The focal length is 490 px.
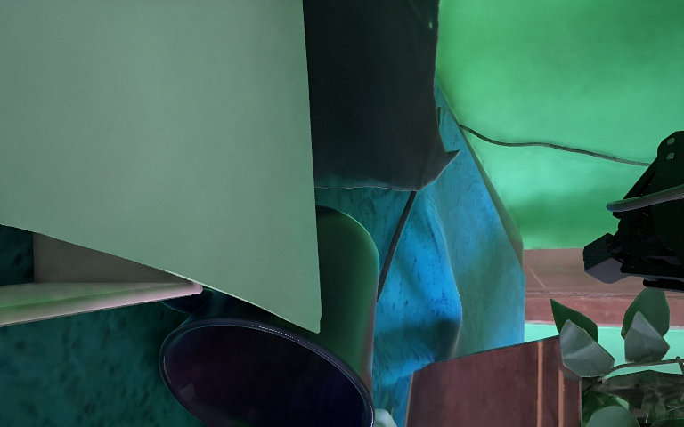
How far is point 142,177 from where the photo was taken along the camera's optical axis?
0.127m

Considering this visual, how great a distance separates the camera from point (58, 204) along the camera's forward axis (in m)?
0.109

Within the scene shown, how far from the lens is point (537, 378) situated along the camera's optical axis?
1.330 ft

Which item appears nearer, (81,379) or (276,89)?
(276,89)

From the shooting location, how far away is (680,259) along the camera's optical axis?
21.4 centimetres

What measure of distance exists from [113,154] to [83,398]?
12.4 cm

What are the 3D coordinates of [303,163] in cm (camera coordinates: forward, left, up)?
(18.6, 1.5, 1.9)

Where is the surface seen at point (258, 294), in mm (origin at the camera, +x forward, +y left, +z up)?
(157, 26, -26)

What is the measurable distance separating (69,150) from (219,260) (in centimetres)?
5.0

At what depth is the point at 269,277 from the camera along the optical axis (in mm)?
163

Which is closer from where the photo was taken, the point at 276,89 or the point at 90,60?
the point at 90,60

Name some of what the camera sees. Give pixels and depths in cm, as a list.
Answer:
- black cord (382, 274): 41.7 cm

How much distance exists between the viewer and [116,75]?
124 millimetres

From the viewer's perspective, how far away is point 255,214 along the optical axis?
160mm

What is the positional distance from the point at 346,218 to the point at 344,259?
1.28 inches

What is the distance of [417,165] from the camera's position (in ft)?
1.395

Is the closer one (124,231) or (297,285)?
(124,231)

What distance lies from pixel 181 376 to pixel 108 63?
0.160 meters
